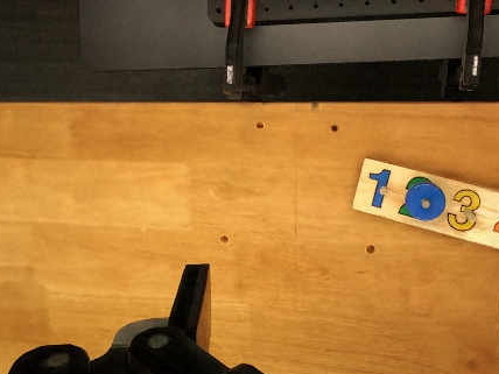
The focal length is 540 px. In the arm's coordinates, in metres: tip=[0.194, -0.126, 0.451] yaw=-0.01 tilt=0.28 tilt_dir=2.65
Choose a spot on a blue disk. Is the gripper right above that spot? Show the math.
Blue disk: at (421, 190)
Going straight down, the gripper lands at: (376, 160)
Gap right in the image ≈ 0.043 m
Gap up in the image ≈ -0.027 m
Image right, in the arm's axes = (cos(yaw), sin(yaw)) = (cos(-0.01), sin(-0.01)) = (1.000, -0.010)
Image up, in the arm's axes = (-sin(yaw), cos(yaw)) = (0.010, 1.000)
Move = gap right × image right + gap up × image up = 0.043 × (1.000, -0.010) + (-0.027) × (0.010, 1.000) = (0.043, -0.027) m
New position = tip + move = (0.194, -0.126) + (0.043, -0.027) = (0.237, -0.153) m
Distance to move = √(0.043² + (-0.027)²) = 0.051 m
Lined up (within 0.02 m)? 0.051 ≥ 0.02, so no
